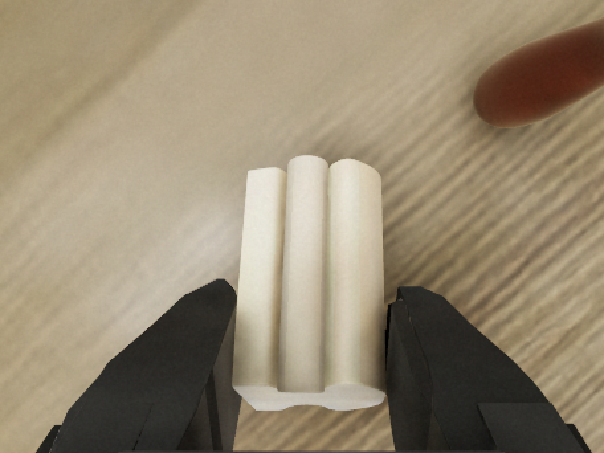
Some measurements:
[request] Report the point-to-point distance between the grooved wooden block @ (346,203) and the thin wooden stick @ (301,331).
[reply] 2.7 centimetres
[request] Report the point-to-point distance between pixel (292,131) and pixel (352,447).
[reply] 9.9 centimetres
[request] Report the point-to-point distance between pixel (470,36) and pixel (292,448).
[reply] 13.4 centimetres
[request] Report the point-to-point distance between pixel (278,331) and pixel (92,294).
[reply] 7.4 centimetres
